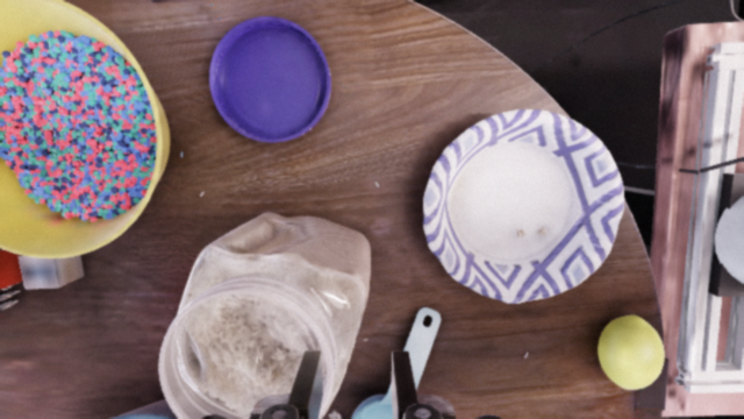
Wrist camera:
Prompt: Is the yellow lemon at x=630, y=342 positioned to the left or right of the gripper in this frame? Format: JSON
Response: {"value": "right"}

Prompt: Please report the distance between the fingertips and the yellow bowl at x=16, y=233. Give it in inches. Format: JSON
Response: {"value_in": 11.2}

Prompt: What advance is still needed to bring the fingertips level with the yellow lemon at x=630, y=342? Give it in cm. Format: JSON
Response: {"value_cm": 13.1}

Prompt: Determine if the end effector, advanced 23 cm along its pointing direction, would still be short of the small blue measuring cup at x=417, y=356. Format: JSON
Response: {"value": false}

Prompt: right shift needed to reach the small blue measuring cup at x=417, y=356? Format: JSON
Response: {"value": true}

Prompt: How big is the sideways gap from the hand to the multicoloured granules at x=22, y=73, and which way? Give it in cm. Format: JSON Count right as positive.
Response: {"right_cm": -25.5}

